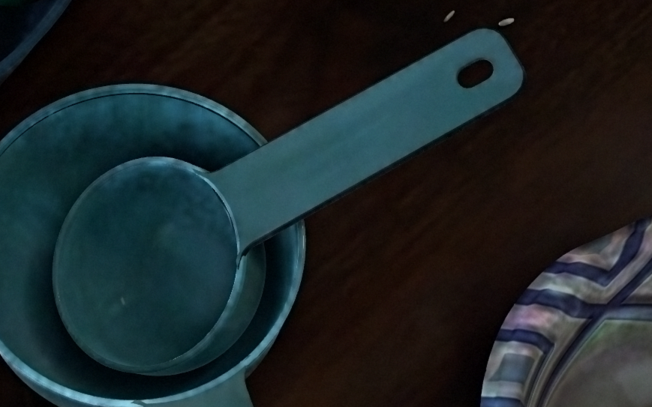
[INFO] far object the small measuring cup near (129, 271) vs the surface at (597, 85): the surface at (597, 85)
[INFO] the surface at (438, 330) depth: 14.0in
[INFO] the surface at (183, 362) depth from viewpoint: 11.9in
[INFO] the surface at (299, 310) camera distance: 13.8in
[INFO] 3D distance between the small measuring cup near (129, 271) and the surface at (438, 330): 3.8in
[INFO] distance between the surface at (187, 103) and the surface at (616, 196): 6.1in
